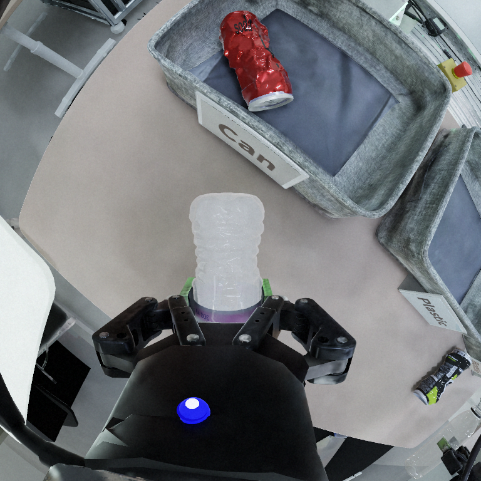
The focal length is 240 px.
What's the left-right separation from the fingertips to the plastic sign at [422, 304]? (Unit: centimeters) A rough figure will do. -> Right: 27 centimetres.
What's the left-right separation from the fingertips to the crumpled red can at [258, 87]? (Unit: centimeters) A rough figure will do. -> Right: 3 centimetres.
What's the left-right separation from the fingertips to the can sign at [263, 149]? (Unit: centimeters) A rough figure will do. -> Right: 3 centimetres.
What is the depth gap between the gripper fingertips and the can sign at [263, 149], along the approach direction only? (Unit: centimeters) A rough figure will do. -> 3 centimetres.
Please tell me the depth of the crumpled red can at [258, 87] as seen from the camera. (Unit: centimeters) A rough figure will do. -> 20 centimetres.
